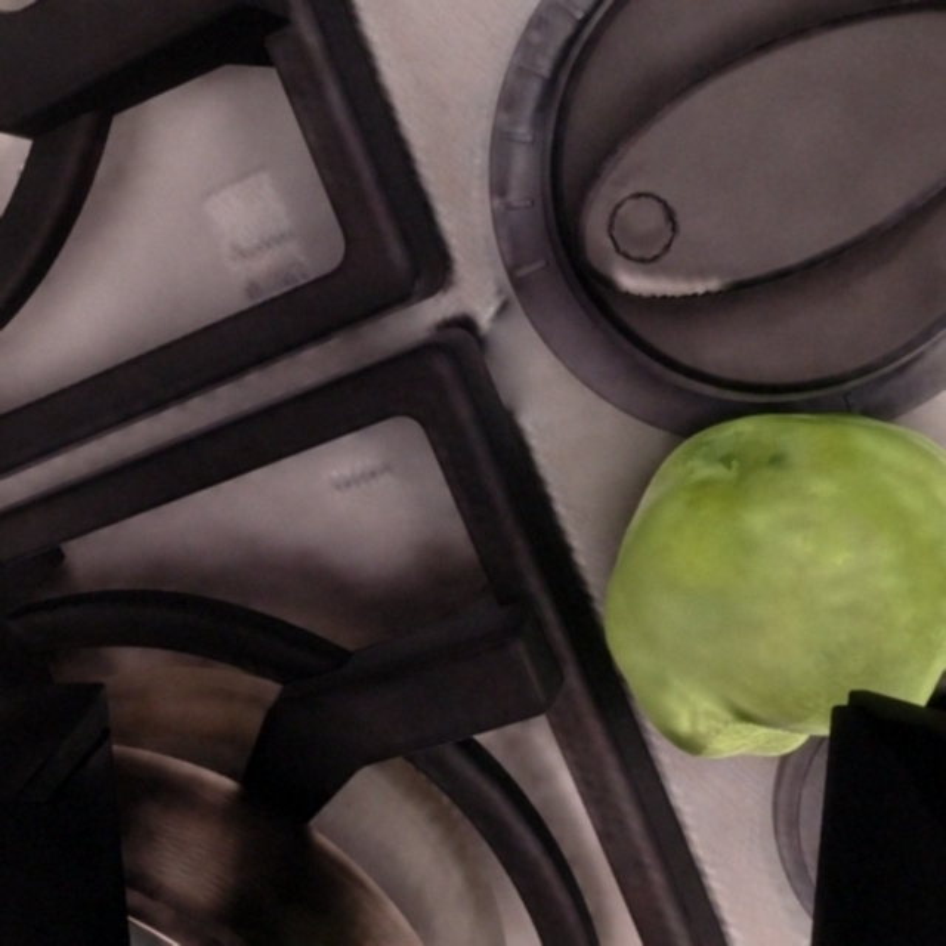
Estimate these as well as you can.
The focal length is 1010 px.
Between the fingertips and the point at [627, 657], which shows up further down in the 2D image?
In the 2D image, the fingertips appear further down.
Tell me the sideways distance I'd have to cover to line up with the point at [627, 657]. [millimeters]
Roughly 15 mm to the right for the point at [627, 657].
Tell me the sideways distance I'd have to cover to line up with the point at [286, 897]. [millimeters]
Roughly 18 mm to the left for the point at [286, 897].
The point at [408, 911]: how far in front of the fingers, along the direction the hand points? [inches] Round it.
About 2 in.
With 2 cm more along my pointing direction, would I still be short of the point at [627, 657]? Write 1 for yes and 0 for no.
1
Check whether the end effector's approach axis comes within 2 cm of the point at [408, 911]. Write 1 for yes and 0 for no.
0
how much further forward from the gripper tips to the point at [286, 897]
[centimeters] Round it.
I'd say 2 cm.
